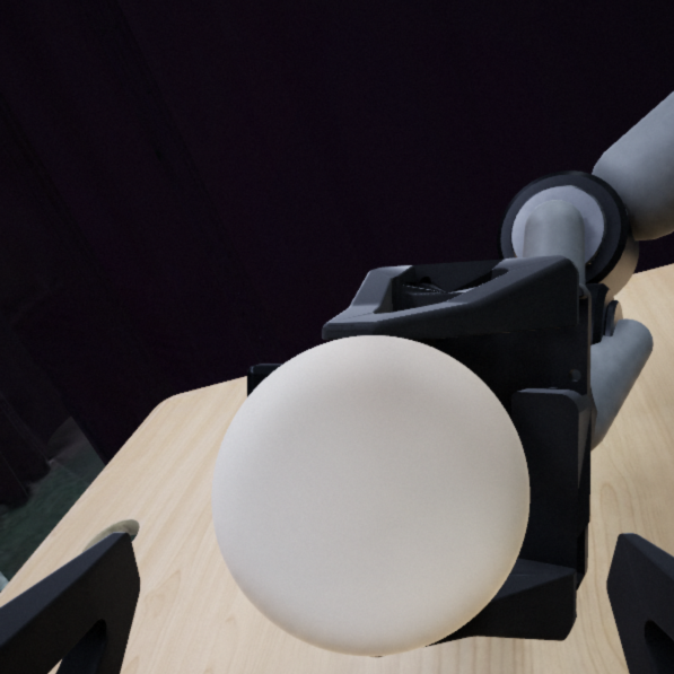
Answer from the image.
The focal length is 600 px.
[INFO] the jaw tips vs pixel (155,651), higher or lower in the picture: higher
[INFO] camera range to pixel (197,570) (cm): 41
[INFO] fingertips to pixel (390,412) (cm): 3
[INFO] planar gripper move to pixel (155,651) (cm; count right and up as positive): (-13, -23)
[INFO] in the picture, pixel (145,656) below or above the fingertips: below
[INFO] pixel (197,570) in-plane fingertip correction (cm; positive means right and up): (-12, -23)
